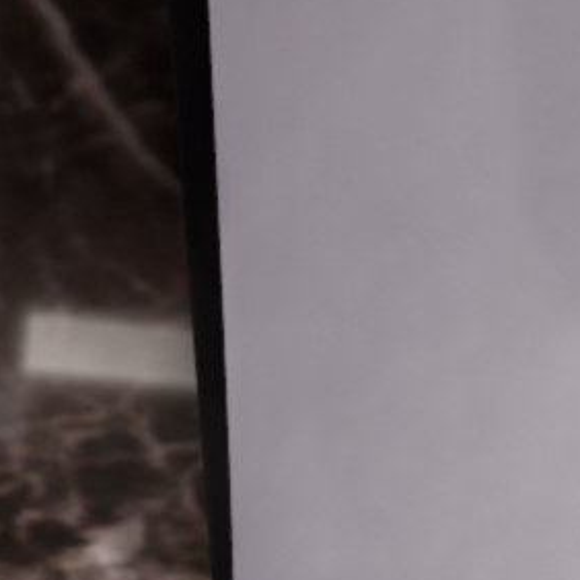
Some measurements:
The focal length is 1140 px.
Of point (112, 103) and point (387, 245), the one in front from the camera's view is point (387, 245).
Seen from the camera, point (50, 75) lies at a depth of 12 centimetres.
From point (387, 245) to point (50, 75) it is 5 centimetres.
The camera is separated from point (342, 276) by 8 centimetres.
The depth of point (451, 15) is 7 centimetres.
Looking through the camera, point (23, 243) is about 12 centimetres away.
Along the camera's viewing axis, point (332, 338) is 8 centimetres out.
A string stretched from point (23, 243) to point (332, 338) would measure 6 centimetres.
